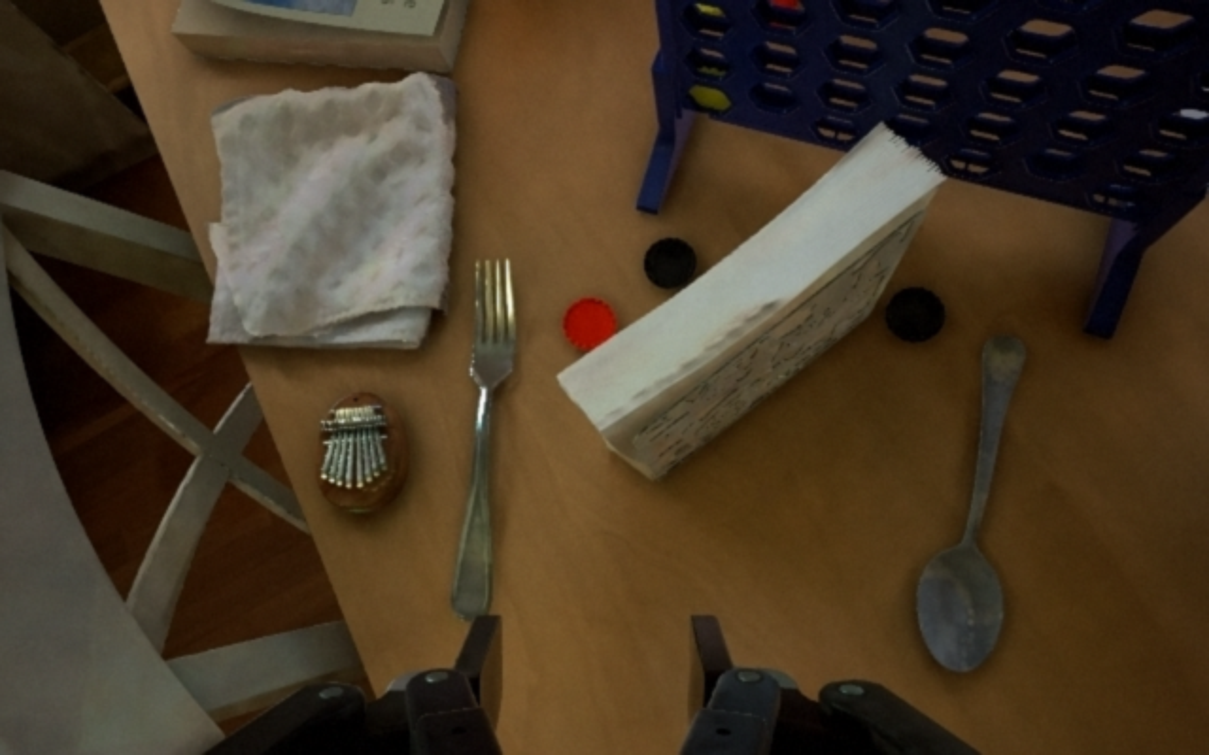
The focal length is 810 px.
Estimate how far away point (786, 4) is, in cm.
51.8
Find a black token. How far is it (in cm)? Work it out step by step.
Location: (681, 259)
Edge pixels: (644, 264), (697, 264)
Span in the image = 697 - 644 = 53 px
Actual span: about 3.1 cm
Depth = focal length * actual span / span in the image = 810 * 3.1 / 53 = 47.4 cm
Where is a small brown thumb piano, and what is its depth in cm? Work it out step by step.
Location: (357, 444)
Edge pixels: (362, 392), (362, 511)
Span in the image = 511 - 392 = 119 px
Actual span: about 7.0 cm
Depth = focal length * actual span / span in the image = 810 * 7.0 / 119 = 47.6 cm
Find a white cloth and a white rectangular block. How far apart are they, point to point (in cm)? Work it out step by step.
White cloth: at (286, 246), depth: about 49.9 cm
White rectangular block: at (892, 250), depth: about 34.9 cm
Offset in the image plane: about 32.2 cm
Depth offset = 49.9 - 34.9 = 15.0 cm
Straight-line distance = sqrt(offset in the image plane^2 + depth offset^2) = sqrt(32.2^2 + 15.0^2) = 35.5 cm
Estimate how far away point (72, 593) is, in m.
0.390
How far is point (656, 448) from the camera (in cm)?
37.2
